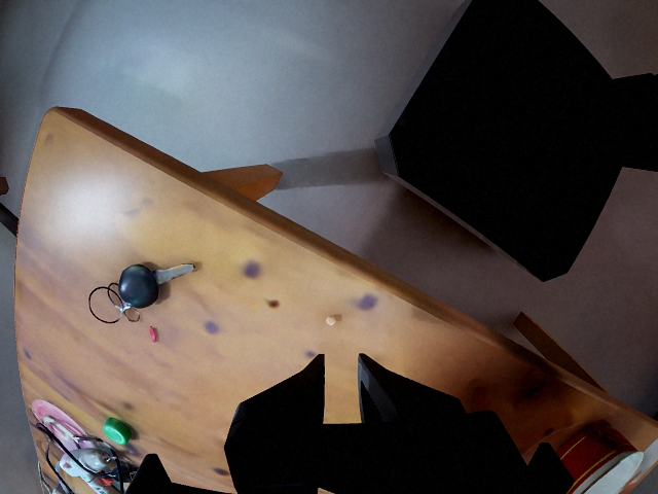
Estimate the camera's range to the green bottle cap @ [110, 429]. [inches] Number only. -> 8.9
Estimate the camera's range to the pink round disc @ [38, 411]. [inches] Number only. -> 9.6
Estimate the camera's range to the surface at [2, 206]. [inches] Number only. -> 34.3
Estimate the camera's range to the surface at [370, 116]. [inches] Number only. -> 32.9
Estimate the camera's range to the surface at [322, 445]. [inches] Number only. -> 2.5
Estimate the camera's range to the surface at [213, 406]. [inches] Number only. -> 8.9
